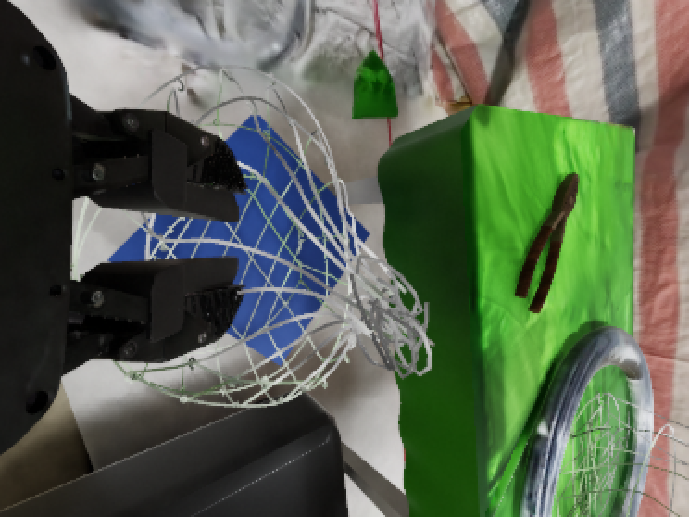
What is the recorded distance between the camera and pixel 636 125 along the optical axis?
0.78 meters

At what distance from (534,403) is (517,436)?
0.157 feet

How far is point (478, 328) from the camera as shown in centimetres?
31.8

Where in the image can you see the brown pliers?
(563, 202)

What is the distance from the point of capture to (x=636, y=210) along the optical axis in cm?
77.2

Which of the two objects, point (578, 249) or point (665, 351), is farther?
point (665, 351)

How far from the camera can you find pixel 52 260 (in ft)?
0.22

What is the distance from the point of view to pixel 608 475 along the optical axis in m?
0.56

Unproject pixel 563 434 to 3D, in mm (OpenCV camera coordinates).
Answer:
(264, 210, 370)

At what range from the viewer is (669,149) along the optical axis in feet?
2.39

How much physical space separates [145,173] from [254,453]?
0.55 meters

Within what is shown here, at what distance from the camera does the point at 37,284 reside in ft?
0.21

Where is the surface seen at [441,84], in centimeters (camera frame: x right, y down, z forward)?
(32.7, -57.9, 103.2)

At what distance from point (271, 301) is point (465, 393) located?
0.28 m

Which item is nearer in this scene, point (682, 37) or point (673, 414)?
point (682, 37)

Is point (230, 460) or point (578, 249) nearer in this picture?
point (578, 249)

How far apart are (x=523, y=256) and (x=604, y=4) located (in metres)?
0.76

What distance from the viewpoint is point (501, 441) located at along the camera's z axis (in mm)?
353
